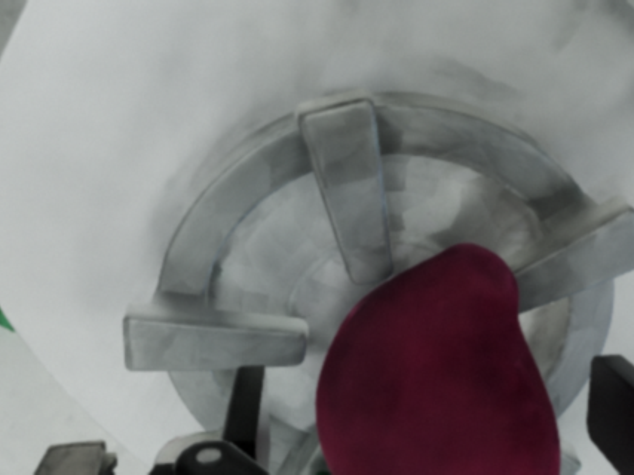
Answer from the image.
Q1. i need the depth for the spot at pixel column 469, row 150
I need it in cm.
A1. The spot at pixel column 469, row 150 sits about 16.4 cm away.

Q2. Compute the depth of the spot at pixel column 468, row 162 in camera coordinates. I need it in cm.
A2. 16.6 cm.

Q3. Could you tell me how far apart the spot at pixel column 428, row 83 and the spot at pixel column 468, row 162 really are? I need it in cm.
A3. I get 2.3 cm.

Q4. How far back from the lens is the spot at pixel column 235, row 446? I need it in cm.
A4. 11.5 cm.

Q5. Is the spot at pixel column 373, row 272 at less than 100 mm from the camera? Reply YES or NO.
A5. NO

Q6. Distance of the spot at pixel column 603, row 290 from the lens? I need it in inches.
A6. 7.2 in or so.

